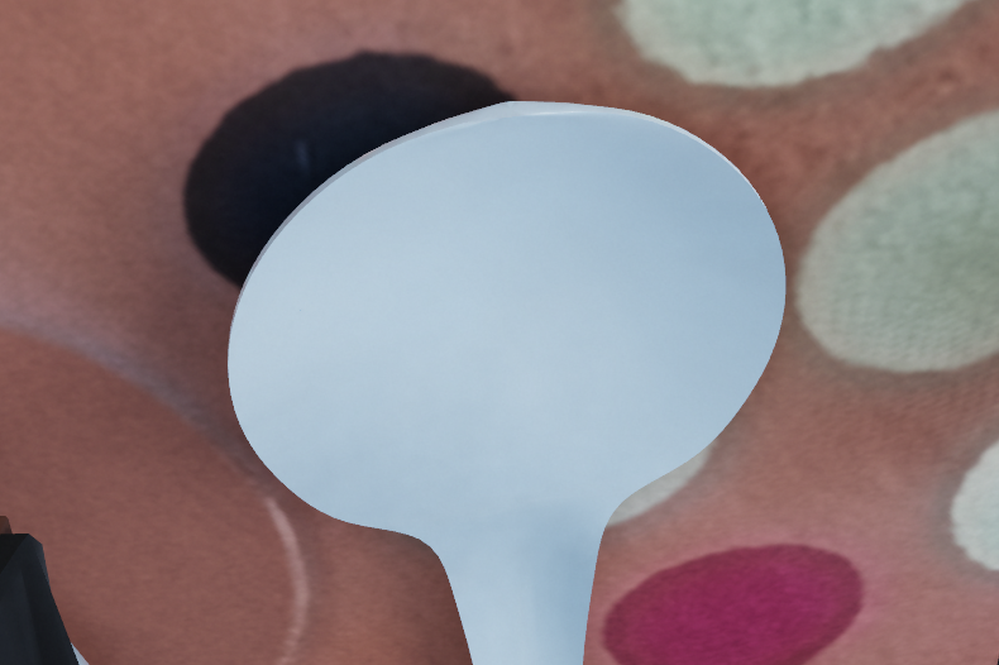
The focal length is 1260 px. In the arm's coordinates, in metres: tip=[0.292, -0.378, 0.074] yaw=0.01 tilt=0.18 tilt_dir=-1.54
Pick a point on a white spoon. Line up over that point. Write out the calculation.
White spoon: pixel (645, 305)
Where the gripper would land: (544, 282)
Error right in the picture ≈ 0.011 m
Error up in the picture ≈ -0.003 m
Picture right, in the arm's axes = (cos(yaw), sin(yaw)) = (cos(0.01), sin(0.01)) = (1.000, 0.010)
Picture up, in the arm's axes = (-sin(yaw), cos(yaw)) = (-0.010, 1.000)
Move = error right × picture right + error up × picture up = 0.011 × (1.000, 0.010) + (-0.003) × (-0.010, 1.000) = (0.011, -0.003) m
Target = tip + move = (0.292, -0.378) + (0.011, -0.003) = (0.303, -0.381) m
Length of the move = √(0.011² + (-0.003)²) = 0.011 m
Lined up before the move (within 0.02 m)? 0.011 < 0.02, so yes
